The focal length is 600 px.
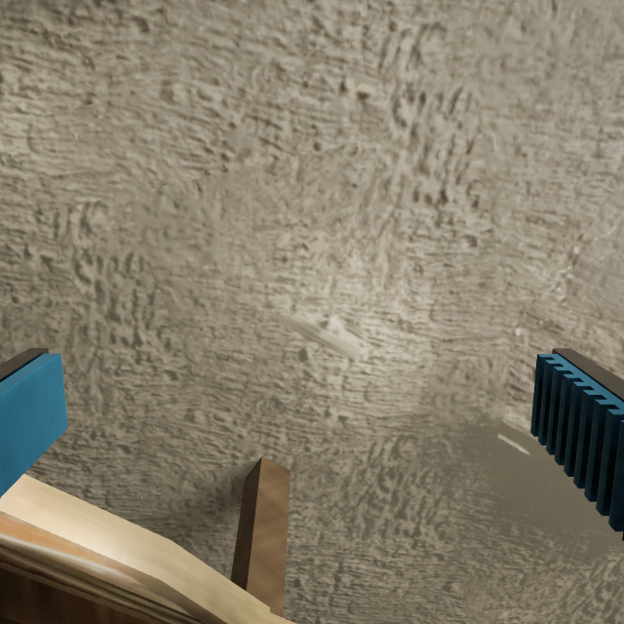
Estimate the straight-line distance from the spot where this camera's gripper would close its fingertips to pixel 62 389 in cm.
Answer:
4.6

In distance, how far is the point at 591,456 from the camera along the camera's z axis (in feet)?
0.305

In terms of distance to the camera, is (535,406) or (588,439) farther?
(535,406)

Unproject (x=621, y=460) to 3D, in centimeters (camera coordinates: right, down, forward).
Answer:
(4.3, 2.1, 8.4)

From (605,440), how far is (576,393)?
0.037ft

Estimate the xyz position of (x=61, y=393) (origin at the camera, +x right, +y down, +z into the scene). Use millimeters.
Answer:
(-48, 16, 117)

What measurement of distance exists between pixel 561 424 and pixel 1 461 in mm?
92

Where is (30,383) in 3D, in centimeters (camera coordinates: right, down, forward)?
(-4.8, 1.2, 10.4)

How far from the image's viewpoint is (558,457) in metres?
0.105

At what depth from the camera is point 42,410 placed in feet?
0.356

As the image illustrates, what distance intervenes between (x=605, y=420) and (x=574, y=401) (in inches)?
0.42

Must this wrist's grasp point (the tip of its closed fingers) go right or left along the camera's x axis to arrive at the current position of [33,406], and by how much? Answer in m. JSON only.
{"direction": "left", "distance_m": 0.046}

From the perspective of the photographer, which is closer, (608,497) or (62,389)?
(608,497)

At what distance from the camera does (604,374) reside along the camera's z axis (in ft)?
0.334

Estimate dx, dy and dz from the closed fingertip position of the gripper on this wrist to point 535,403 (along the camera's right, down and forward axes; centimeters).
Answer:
(4.5, 0.2, -0.2)

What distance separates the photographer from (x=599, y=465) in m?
0.092

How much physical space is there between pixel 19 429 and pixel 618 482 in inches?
3.65

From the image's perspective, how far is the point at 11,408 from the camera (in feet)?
0.319

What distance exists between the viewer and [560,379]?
0.347 ft

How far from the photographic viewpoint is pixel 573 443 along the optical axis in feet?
0.328

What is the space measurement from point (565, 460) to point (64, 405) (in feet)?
0.305

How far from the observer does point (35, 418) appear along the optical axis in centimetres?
10.6
